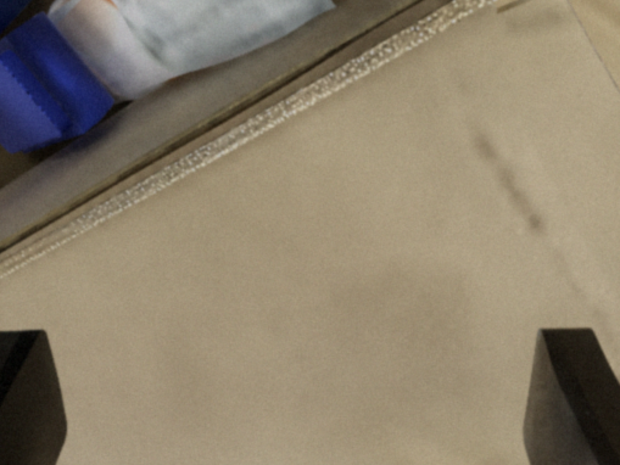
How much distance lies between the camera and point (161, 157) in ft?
0.442

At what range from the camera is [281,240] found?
13.9cm

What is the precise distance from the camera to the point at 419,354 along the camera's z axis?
148mm

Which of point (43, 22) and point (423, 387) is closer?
point (423, 387)

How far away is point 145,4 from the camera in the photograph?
183 mm

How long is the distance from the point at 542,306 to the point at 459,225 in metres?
0.023

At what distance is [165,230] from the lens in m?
0.144

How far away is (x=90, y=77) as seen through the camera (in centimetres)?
22.0

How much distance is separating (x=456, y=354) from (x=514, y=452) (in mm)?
32

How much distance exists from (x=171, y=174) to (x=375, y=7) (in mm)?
47

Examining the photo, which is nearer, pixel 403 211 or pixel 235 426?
pixel 403 211

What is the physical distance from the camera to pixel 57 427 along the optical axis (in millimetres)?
108

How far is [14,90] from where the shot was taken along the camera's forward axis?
8.20 inches

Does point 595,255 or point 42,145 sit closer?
point 595,255

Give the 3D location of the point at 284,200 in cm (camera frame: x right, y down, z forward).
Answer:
(-0.5, -0.6, 13.3)

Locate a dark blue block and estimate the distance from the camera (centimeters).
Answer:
[42,96], 20.5 centimeters

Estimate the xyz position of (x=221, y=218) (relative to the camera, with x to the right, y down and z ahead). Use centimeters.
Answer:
(-1.7, -0.3, 13.9)

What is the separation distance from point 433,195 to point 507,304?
0.027m
